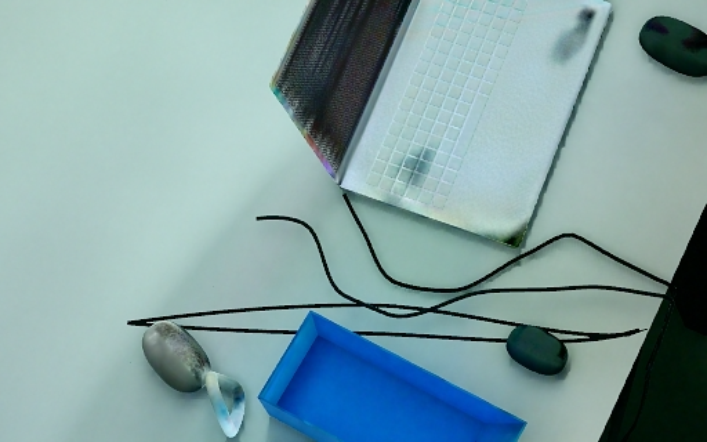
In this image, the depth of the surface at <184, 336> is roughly 6.2 feet.
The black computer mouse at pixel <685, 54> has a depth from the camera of 6.6 feet.
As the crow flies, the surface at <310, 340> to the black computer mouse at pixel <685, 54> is 2.0 feet.
